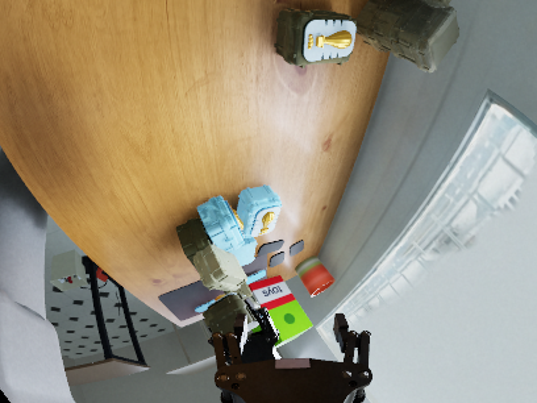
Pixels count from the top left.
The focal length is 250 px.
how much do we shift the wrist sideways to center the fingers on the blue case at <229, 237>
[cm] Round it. 10 to the left
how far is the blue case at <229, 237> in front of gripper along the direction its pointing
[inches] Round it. 9
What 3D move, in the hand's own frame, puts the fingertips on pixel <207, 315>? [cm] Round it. 12 to the left, 10 down, 12 forward
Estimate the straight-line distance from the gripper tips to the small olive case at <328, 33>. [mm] 300
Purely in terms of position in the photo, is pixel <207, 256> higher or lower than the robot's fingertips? higher
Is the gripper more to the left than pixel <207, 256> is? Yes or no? no
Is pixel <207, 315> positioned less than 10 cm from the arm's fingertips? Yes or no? no
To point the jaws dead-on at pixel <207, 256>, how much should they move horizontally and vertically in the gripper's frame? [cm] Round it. 13 to the left, 4 down
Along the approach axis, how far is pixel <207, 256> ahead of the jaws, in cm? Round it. 20
